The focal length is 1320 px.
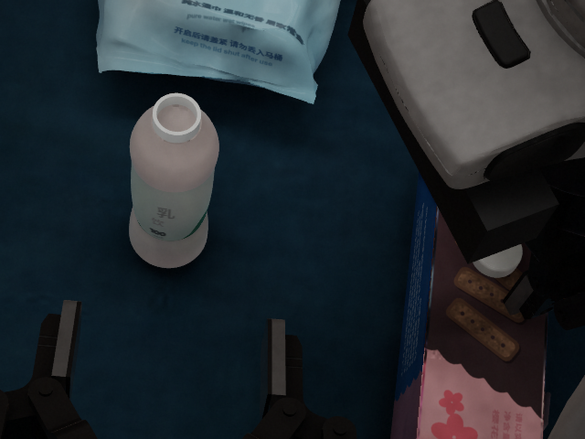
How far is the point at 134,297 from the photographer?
0.609m

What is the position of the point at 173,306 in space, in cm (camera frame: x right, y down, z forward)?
(-5.5, 4.0, 60.9)

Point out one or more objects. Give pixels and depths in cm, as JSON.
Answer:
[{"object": "white small bottle", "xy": [165, 167], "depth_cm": 52.6}]

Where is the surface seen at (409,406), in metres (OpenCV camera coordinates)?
(0.050, 0.081, 0.570)

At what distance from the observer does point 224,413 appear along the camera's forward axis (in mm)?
590

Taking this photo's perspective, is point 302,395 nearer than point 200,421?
Yes

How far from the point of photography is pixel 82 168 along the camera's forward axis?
24.95 inches

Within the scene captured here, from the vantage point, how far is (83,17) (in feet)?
2.199

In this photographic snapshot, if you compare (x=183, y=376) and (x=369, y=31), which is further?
(x=183, y=376)

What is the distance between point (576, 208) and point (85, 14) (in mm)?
301

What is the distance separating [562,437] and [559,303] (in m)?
0.426

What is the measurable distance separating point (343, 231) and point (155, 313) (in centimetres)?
9.9

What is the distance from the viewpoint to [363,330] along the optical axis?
0.615 metres

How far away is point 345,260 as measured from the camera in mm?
629

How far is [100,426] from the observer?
0.581 meters

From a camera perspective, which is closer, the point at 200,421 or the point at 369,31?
the point at 369,31

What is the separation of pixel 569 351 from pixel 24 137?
280mm

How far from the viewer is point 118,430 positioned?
0.581 m
